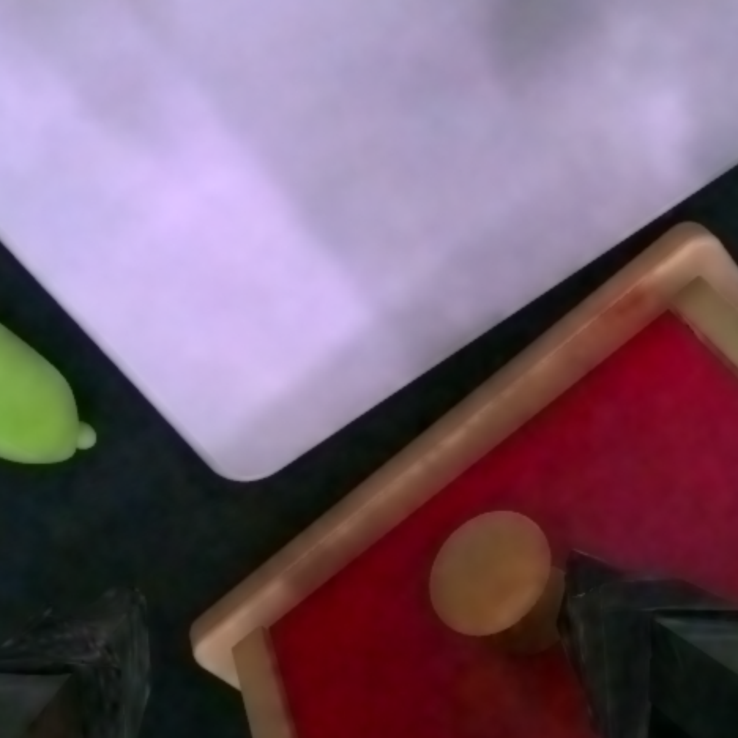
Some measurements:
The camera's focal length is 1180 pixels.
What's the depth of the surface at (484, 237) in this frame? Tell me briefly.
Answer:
23.7 centimetres, roughly.
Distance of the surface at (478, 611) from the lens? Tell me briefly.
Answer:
20.6 centimetres from the camera.
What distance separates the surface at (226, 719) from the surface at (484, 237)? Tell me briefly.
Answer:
Roughly 14.4 centimetres in a straight line.
